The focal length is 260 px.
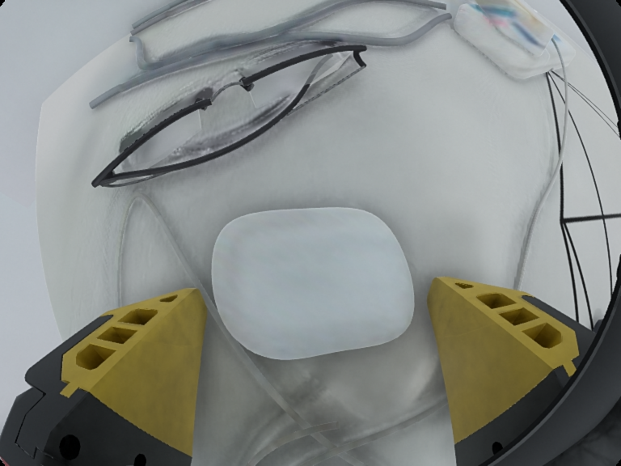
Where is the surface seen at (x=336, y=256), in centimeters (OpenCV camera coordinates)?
(0.8, 0.8, 8.4)

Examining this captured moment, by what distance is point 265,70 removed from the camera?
10.5 centimetres

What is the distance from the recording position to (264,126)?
0.392ft

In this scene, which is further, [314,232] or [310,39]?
[310,39]

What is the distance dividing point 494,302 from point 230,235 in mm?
94

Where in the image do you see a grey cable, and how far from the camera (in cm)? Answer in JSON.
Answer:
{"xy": [265, 41], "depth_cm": 15.0}

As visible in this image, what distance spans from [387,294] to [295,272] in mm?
30

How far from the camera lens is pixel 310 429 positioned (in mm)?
77

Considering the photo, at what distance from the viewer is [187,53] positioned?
15.1 centimetres

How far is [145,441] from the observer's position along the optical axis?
4.5 centimetres

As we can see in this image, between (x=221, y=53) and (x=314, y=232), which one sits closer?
(x=314, y=232)

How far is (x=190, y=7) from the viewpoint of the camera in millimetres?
199

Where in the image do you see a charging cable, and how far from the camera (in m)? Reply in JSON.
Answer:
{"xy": [348, 446], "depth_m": 0.076}

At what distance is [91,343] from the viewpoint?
0.050 meters

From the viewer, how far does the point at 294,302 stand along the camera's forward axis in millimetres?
79

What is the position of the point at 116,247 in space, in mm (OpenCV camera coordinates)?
(-95, 7, 106)

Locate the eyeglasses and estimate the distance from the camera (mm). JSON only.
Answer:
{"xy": [273, 87], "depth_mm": 120}

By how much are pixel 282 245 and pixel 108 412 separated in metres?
0.070

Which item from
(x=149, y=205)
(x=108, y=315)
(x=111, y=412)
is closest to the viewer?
(x=111, y=412)
